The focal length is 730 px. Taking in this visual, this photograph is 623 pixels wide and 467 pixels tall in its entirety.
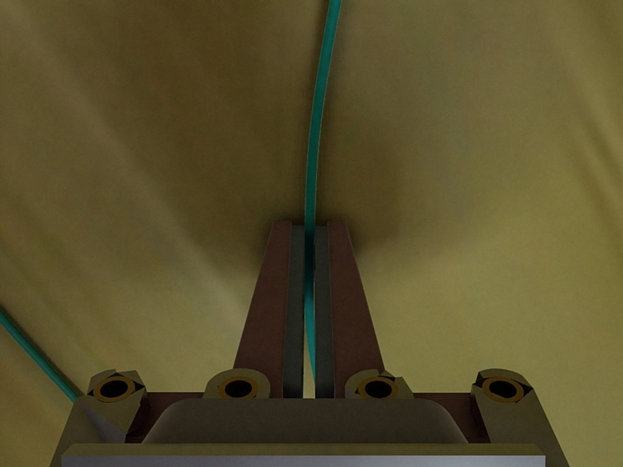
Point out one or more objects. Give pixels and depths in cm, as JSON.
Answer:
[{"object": "teal wire", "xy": [309, 194], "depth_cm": 16.5}]

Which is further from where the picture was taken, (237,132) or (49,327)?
(49,327)

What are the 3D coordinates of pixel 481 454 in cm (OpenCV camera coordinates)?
(1.0, 1.2, 4.1)

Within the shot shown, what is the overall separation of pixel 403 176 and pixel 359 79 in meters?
0.025

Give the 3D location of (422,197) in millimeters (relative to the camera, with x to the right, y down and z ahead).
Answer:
(26, -9, 173)

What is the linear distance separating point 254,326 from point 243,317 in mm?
58

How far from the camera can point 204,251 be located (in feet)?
0.591

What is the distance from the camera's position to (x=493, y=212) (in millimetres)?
175

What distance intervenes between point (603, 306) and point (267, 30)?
10.8 cm

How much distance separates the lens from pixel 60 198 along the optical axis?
0.174 m

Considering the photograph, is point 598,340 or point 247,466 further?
point 598,340

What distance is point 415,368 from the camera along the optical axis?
19.4 cm

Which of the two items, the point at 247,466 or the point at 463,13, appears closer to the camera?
the point at 247,466

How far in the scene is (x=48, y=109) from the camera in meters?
0.165

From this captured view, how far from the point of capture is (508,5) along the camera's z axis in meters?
0.155

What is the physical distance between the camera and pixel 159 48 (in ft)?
0.523

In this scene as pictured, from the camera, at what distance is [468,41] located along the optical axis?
0.518 ft

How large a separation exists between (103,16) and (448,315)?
0.358ft
